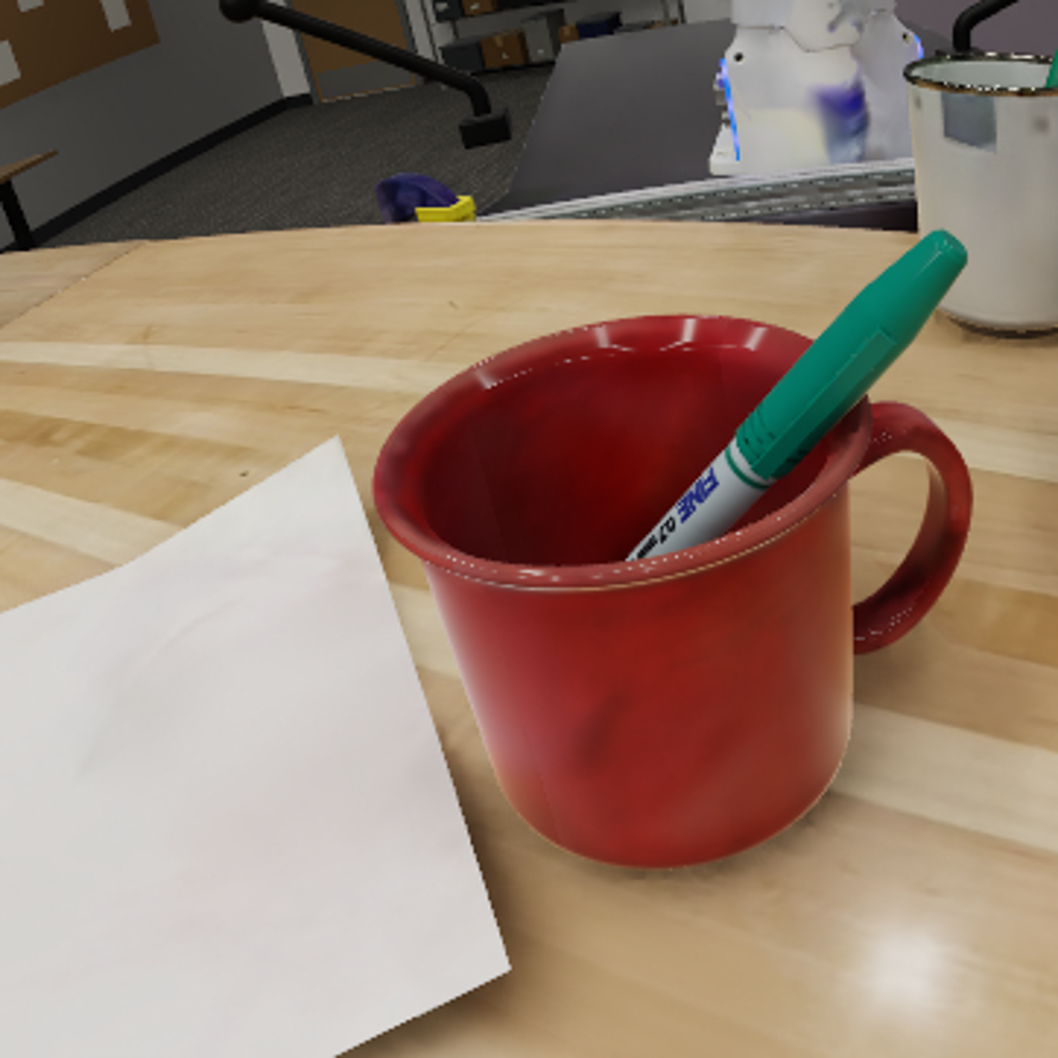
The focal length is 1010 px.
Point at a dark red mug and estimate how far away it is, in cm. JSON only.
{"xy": [679, 711], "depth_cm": 16.2}
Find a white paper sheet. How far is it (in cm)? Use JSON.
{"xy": [261, 857], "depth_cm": 21.6}
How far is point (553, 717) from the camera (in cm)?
17.0
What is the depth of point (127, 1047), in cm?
18.1
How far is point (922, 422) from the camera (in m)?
0.18
